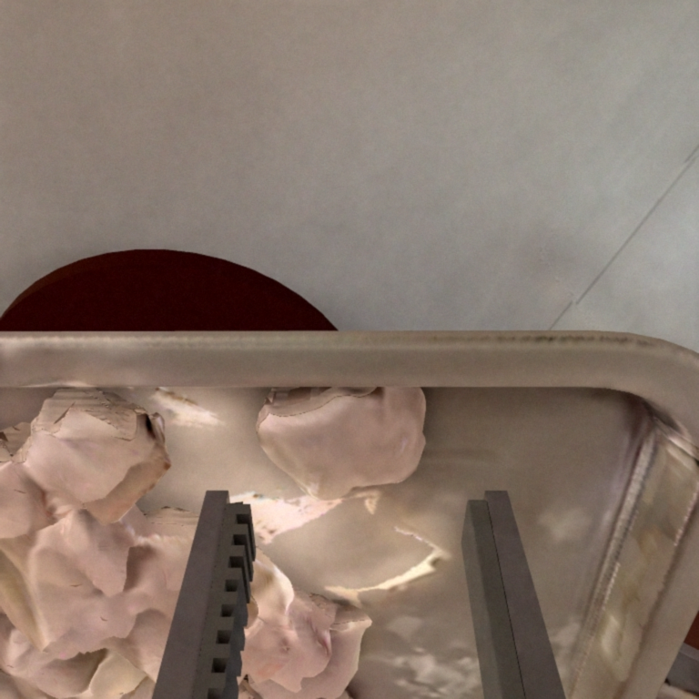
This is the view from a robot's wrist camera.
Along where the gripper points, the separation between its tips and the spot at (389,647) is 3.0 cm.
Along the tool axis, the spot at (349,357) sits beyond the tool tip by 1.7 cm.
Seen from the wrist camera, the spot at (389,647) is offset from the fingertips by 1.0 cm to the right.
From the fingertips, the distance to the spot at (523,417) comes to 4.6 cm.
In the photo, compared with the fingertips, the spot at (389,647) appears lower.
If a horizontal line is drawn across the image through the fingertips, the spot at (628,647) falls below it.
